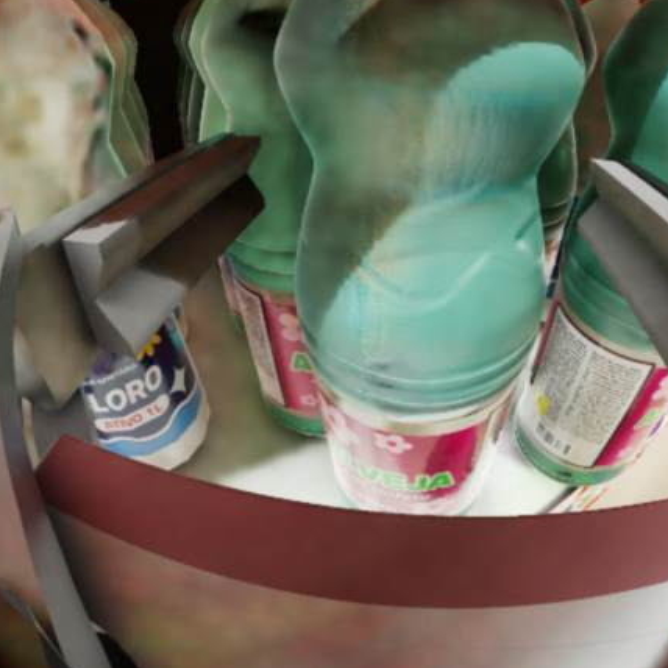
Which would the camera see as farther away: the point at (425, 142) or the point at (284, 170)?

The point at (284, 170) sits farther back.

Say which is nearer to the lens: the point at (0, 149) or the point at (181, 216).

The nearer one is the point at (181, 216).

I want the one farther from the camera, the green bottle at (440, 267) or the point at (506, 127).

The green bottle at (440, 267), it's more distant.

